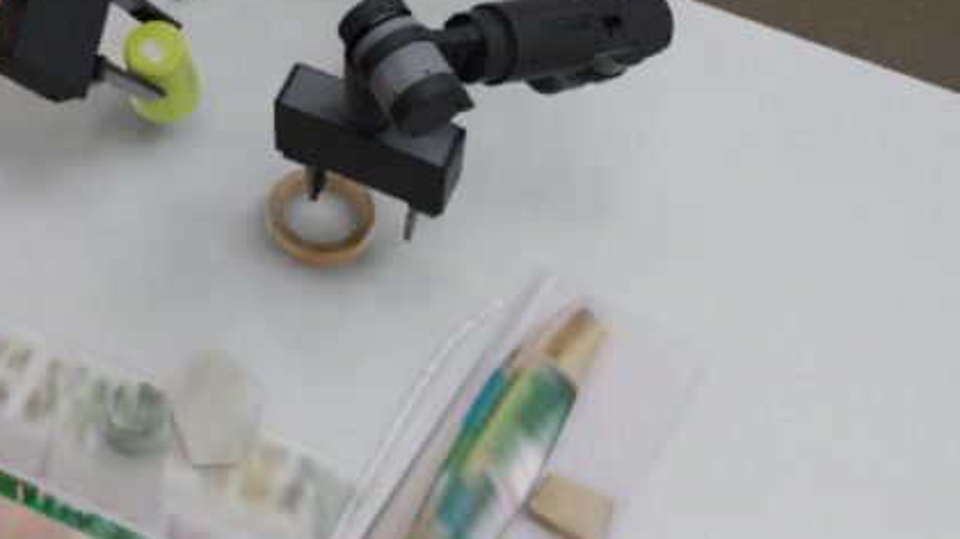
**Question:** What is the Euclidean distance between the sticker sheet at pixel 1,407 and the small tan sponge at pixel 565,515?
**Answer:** about 0.49 m

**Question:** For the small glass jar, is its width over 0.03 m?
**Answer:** yes

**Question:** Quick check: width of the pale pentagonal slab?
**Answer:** about 0.08 m

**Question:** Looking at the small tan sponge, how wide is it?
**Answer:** about 0.06 m

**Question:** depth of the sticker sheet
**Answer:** about 1.81 m

